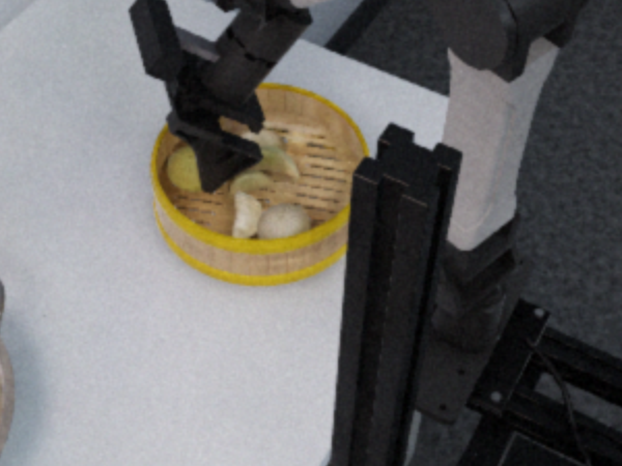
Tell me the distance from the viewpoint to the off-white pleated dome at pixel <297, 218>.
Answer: About 1021 millimetres
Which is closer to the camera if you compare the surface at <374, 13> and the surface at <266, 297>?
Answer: The surface at <266, 297>
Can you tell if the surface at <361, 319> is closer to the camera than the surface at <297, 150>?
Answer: Yes
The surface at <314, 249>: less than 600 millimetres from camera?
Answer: No
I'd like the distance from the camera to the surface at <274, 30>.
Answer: About 940 millimetres
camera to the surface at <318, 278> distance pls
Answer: About 1060 millimetres
